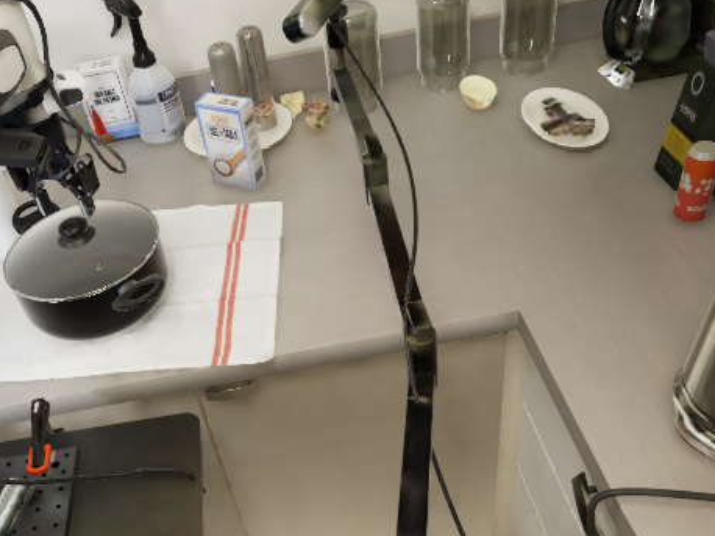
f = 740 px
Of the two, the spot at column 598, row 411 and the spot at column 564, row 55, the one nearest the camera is the spot at column 598, row 411.
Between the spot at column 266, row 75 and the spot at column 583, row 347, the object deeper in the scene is the spot at column 266, row 75.
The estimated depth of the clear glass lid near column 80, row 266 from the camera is 1.05 m.
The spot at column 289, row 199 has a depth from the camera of 1.34 m.
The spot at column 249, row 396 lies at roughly 1.12 m from the camera.
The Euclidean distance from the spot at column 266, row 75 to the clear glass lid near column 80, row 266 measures 0.61 m.
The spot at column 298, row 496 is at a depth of 1.31 m.
